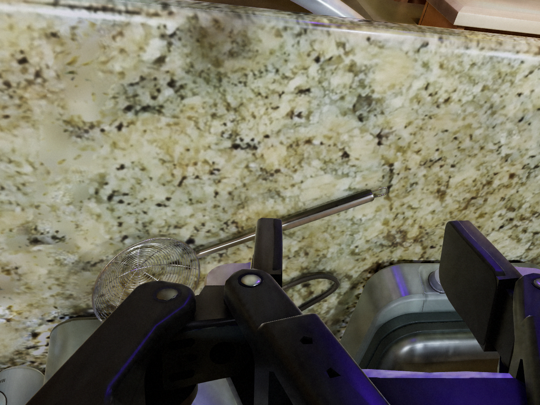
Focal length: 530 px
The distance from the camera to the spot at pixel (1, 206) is twenty-three inches.
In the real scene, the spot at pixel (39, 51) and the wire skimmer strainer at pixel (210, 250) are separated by twelve inches, point to point.
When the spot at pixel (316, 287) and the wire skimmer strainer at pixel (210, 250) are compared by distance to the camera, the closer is the wire skimmer strainer at pixel (210, 250).
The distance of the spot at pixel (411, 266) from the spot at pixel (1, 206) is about twenty-one inches.
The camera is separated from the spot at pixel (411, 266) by thirty inches.
